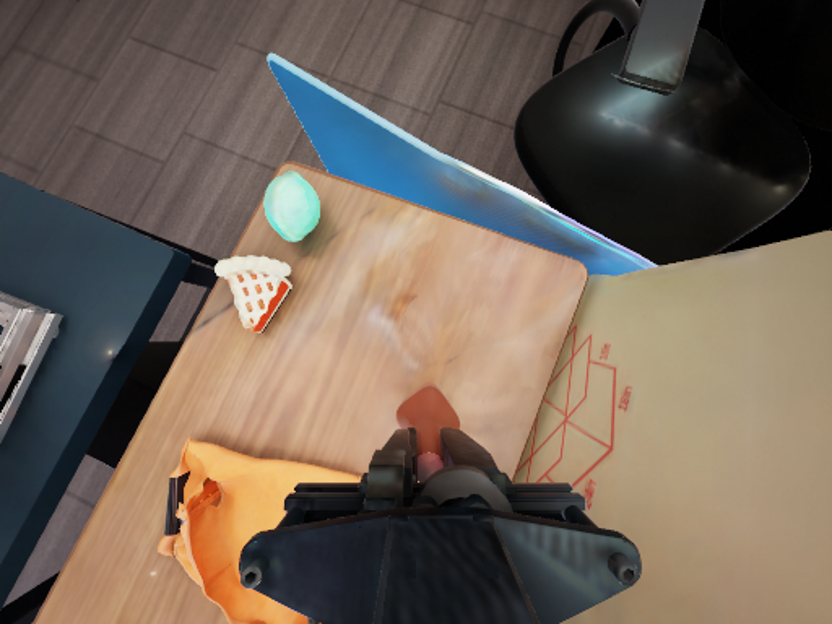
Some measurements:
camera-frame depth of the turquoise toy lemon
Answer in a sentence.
The turquoise toy lemon has a depth from the camera of 214 millimeters.

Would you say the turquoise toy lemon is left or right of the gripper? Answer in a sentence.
The turquoise toy lemon is positioned to the gripper's left.

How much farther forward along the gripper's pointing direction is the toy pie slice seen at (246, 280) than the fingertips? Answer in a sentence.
For the fingertips to be even with the toy pie slice, the arm must advance 88 millimeters.

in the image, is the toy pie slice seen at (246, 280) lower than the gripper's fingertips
No.

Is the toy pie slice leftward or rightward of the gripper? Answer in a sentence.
With respect to the fingers, the toy pie slice is located on the left.

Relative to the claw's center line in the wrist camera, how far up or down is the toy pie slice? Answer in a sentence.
In gripper coordinates, the vertical delta from the gripper's pointing axis to the toy pie slice is 112 millimeters up.

